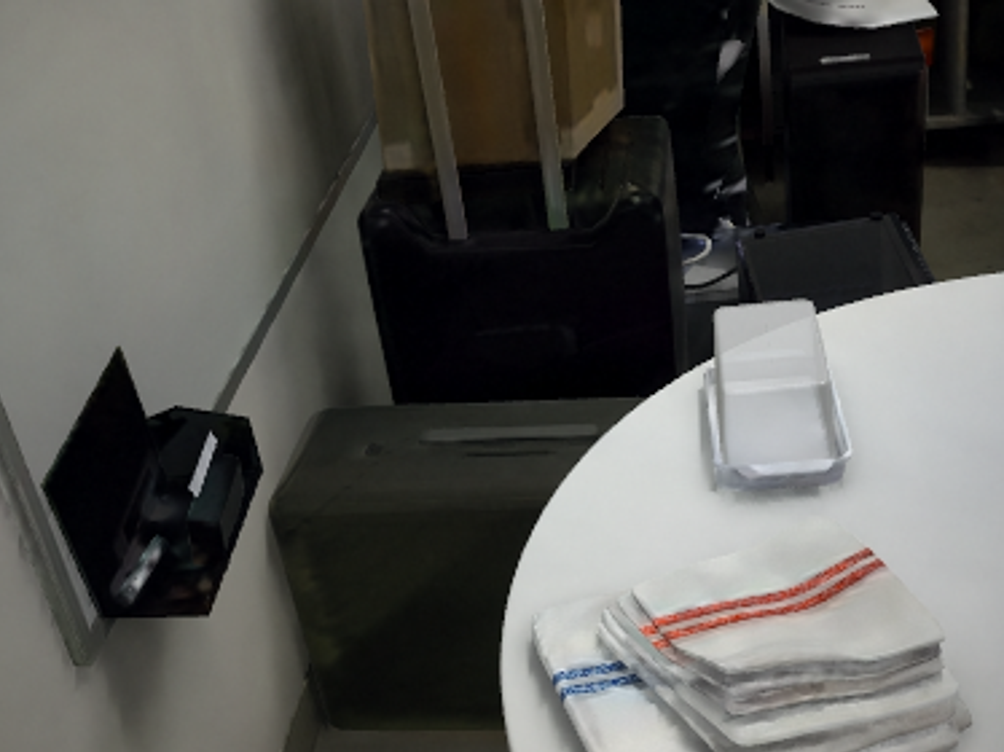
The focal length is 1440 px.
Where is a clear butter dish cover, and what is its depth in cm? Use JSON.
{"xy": [758, 390], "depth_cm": 101.4}
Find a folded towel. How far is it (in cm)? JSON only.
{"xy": [777, 616], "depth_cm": 86.5}
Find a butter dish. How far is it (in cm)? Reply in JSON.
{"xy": [742, 474], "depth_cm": 103.2}
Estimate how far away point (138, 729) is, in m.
1.404
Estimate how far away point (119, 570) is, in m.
1.340
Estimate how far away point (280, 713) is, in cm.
180.6
